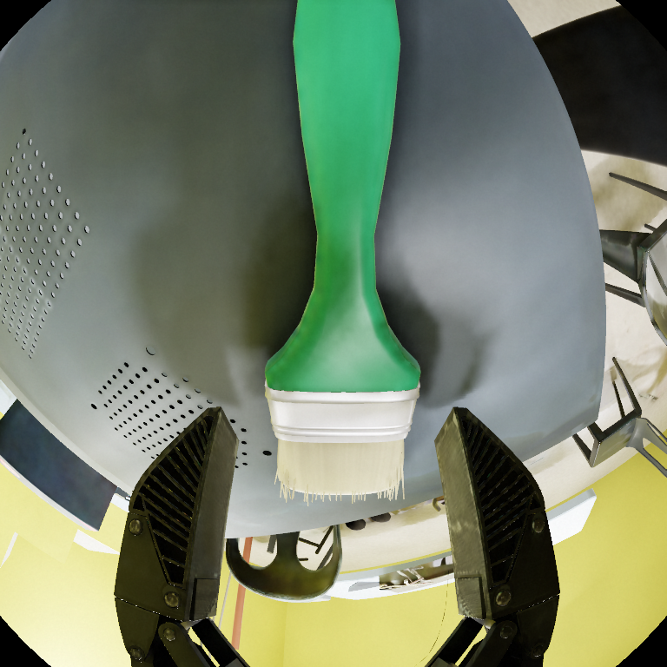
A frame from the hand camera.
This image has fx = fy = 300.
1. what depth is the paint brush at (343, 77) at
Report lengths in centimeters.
about 4.8 centimetres
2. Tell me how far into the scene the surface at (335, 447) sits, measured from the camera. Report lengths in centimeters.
about 11.2 centimetres
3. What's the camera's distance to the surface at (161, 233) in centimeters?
about 7.9 centimetres
